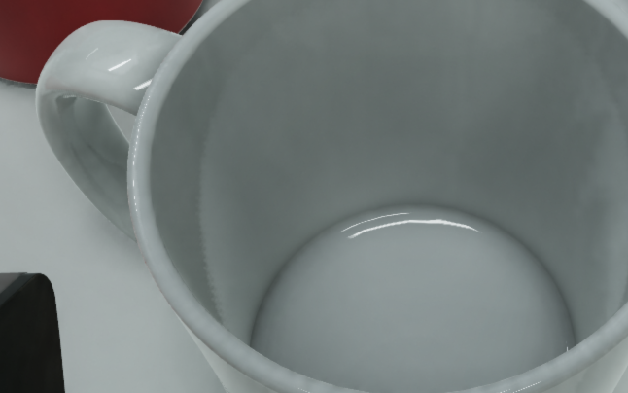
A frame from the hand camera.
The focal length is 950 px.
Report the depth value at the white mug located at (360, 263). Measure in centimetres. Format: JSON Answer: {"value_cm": 22.5}
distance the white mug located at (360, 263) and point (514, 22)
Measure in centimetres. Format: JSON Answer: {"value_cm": 8.1}
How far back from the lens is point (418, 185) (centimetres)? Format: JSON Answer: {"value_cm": 22.0}
